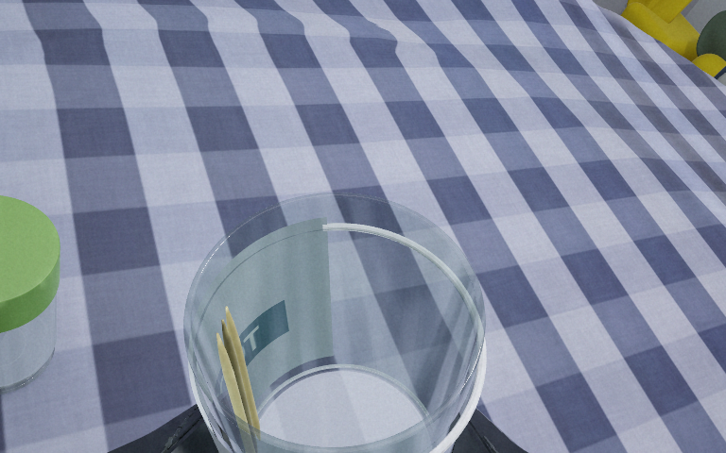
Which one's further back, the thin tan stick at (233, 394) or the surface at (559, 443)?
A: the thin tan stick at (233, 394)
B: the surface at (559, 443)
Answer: B: the surface at (559, 443)
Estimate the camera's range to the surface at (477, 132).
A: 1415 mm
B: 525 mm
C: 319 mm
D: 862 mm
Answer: B: 525 mm
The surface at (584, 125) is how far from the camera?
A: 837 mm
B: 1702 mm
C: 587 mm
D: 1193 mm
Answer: C: 587 mm
